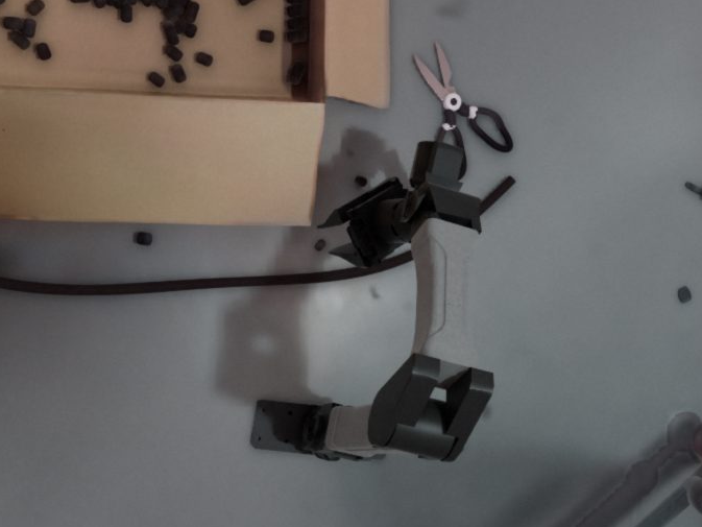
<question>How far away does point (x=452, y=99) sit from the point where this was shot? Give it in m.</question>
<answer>1.40</answer>
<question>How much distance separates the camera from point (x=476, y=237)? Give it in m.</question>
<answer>1.09</answer>
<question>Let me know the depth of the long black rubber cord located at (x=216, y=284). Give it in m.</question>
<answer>1.33</answer>
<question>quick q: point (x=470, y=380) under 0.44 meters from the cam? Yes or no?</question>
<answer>No</answer>
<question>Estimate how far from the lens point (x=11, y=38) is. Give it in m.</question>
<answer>1.22</answer>
